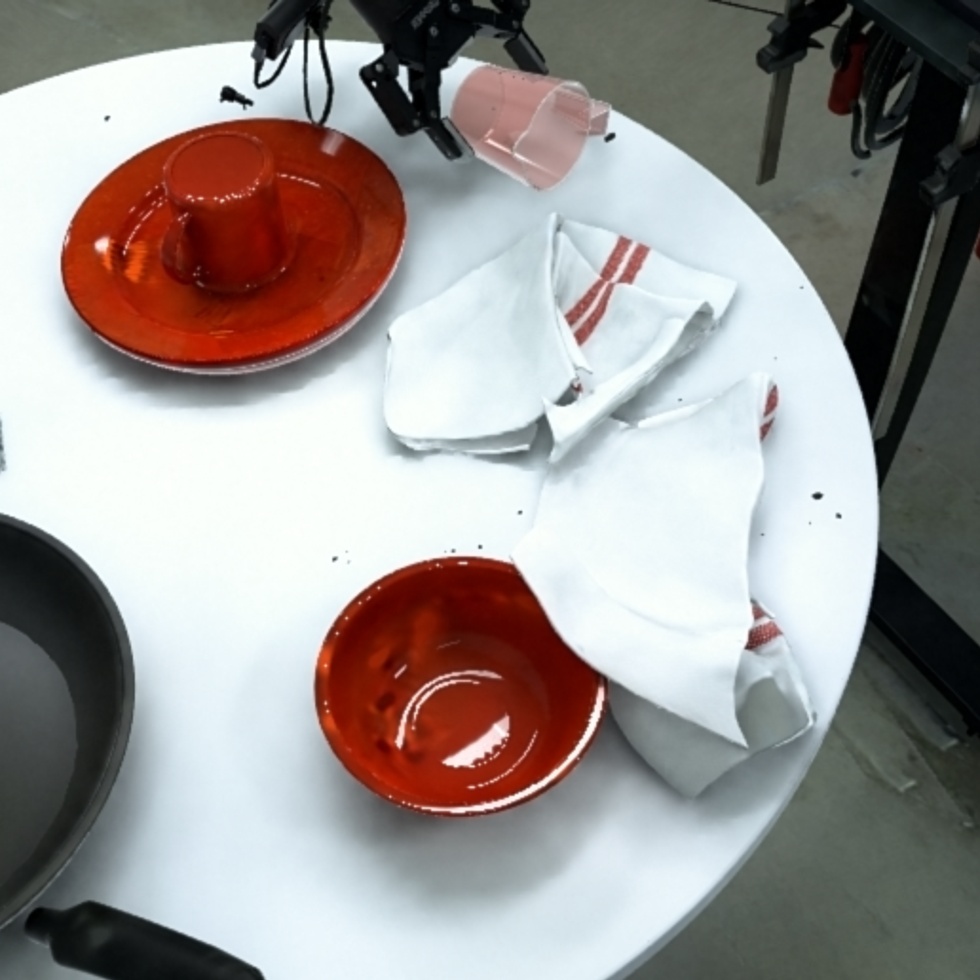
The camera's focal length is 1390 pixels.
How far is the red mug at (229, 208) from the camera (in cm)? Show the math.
True size ≈ 11.4 cm
Edges: (229, 131), (229, 294)
Apparent size = 294 - 131 = 163 px
Distance = focal length · true size / apparent size = 1390 · 11.4 / 163 = 97.2 cm
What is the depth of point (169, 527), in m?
0.93
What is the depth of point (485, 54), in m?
2.33
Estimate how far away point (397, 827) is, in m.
0.80
